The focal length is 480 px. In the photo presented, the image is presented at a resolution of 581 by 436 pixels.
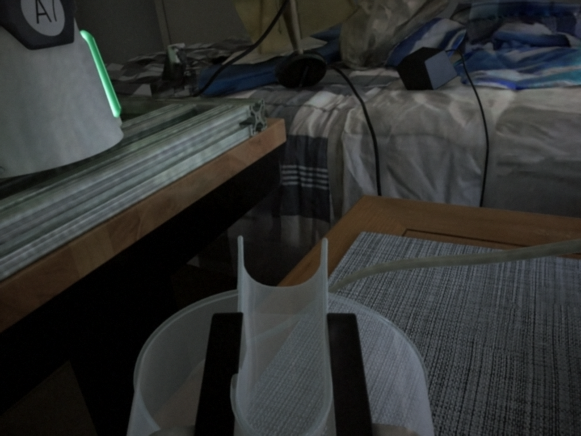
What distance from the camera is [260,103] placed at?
1.879 ft

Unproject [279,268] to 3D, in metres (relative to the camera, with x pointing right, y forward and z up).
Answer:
(-0.024, 1.024, -0.107)

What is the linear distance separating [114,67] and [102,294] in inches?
65.01

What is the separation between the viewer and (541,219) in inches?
20.32

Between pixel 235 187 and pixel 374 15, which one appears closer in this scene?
pixel 235 187

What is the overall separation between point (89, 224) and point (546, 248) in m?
0.315

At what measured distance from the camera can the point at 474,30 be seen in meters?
1.341

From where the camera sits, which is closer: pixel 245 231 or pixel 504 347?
pixel 504 347

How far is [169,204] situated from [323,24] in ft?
3.525

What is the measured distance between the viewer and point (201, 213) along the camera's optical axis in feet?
1.657

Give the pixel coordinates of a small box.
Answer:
(425, 76)

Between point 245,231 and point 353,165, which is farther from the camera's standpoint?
point 245,231

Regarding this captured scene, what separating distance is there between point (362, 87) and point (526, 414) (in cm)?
84.0

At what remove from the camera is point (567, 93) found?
86.8 centimetres

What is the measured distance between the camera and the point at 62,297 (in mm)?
361

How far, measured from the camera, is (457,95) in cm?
93.7

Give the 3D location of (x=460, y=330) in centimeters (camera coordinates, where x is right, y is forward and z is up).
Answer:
(13.1, 36.9, -8.6)

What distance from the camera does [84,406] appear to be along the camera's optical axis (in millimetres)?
1170
